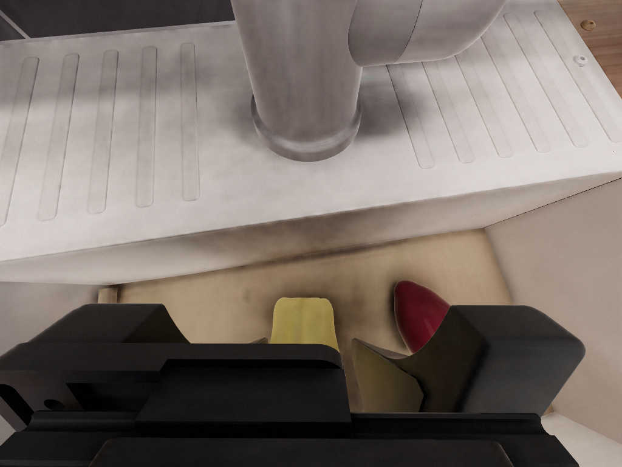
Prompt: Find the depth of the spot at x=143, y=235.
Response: Roughly 8.5 cm

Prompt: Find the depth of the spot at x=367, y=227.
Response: Roughly 12.7 cm

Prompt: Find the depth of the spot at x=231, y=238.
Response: Roughly 10.4 cm

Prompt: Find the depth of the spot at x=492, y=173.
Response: Roughly 9.5 cm

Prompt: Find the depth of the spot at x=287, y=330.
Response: Roughly 13.0 cm

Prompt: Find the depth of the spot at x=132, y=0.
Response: Roughly 10.1 cm

